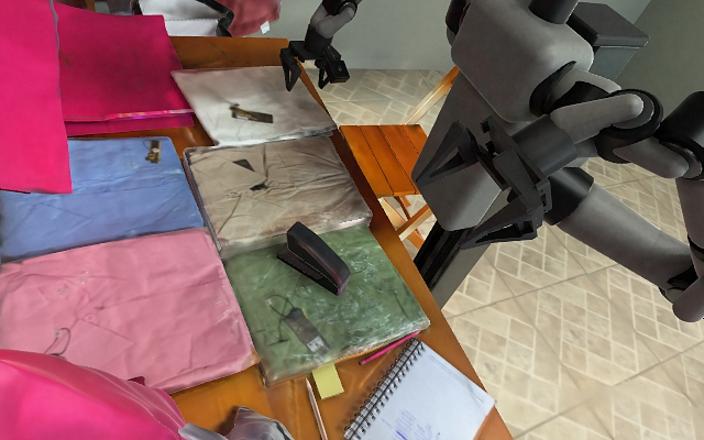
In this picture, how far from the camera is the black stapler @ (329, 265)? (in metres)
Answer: 0.771
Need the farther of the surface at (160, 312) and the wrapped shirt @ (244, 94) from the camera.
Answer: wrapped shirt @ (244, 94)
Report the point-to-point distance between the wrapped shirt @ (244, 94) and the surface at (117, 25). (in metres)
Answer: 0.402
